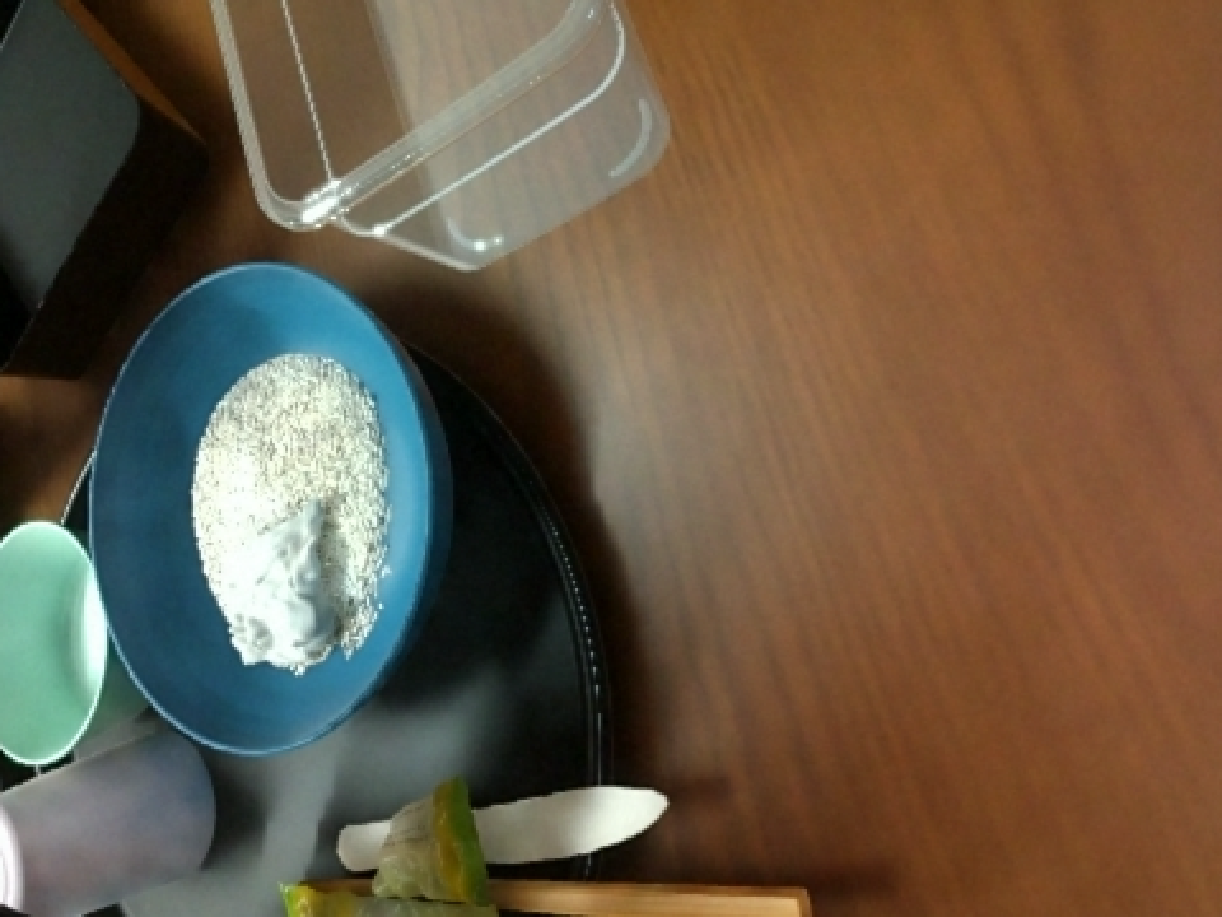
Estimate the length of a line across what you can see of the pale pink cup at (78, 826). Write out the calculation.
Physical span ≈ 6.5 cm
Opposite edges: (56, 769), (110, 903)
Span in pixels = √((110 - 56)² + (903 - 769)²) = 144 px
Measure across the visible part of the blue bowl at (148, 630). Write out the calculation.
Physical span ≈ 20.5 cm
Opposite edges: (271, 263), (271, 753)
Span in pixels = 753 - 263 = 490 px
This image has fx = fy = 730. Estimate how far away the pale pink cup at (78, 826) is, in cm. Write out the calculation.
Depth = focal length × physical span / span in pixels = 730 × 6.5 / 144 = 33.0 cm
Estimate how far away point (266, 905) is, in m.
0.351
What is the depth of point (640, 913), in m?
0.242
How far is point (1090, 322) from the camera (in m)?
0.223
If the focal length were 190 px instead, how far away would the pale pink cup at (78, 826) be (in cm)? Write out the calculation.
Depth = focal length × physical span / span in pixels = 190 × 6.5 / 144 = 8.6 cm
